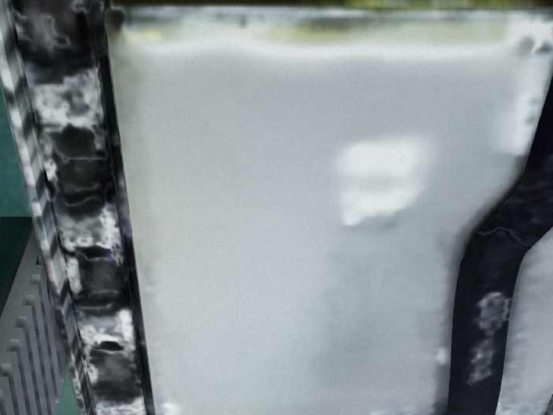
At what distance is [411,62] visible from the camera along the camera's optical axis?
0.095 m

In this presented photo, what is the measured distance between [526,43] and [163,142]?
0.129ft

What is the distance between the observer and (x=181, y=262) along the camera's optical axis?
0.383ft

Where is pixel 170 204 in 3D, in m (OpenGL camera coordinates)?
(-0.012, 0.000, -0.109)

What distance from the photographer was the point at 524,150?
0.104m

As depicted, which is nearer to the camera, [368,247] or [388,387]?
[368,247]

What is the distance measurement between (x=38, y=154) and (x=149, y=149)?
1.4 cm

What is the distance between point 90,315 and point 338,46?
5.5cm

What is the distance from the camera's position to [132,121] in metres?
0.100

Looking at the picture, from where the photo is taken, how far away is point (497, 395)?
136 mm

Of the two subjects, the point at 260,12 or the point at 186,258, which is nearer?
the point at 260,12

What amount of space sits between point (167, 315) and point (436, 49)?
52mm

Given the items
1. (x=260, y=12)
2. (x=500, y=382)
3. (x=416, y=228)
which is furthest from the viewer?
(x=500, y=382)

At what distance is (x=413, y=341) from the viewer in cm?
12.9

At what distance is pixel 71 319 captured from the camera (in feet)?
0.421

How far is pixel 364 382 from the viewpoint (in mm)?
136

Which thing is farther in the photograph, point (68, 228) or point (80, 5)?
point (68, 228)

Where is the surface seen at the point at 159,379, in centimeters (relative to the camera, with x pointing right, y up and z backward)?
(-1.7, -2.5, -13.5)

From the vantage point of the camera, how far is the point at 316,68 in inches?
3.76

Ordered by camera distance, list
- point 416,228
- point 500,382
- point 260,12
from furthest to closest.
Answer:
point 500,382, point 416,228, point 260,12

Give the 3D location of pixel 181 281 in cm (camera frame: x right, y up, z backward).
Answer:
(-1.2, -0.9, -11.9)

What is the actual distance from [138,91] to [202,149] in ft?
0.034
